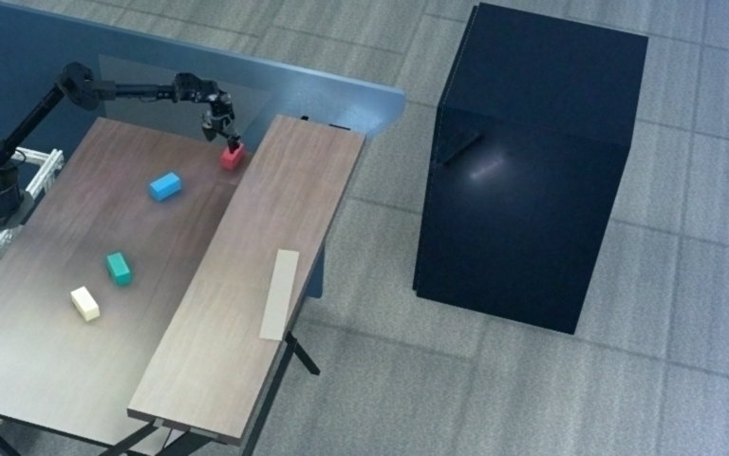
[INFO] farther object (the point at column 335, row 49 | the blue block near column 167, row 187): point at column 335, row 49
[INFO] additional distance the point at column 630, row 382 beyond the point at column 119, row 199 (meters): 0.65
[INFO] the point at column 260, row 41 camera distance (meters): 4.03
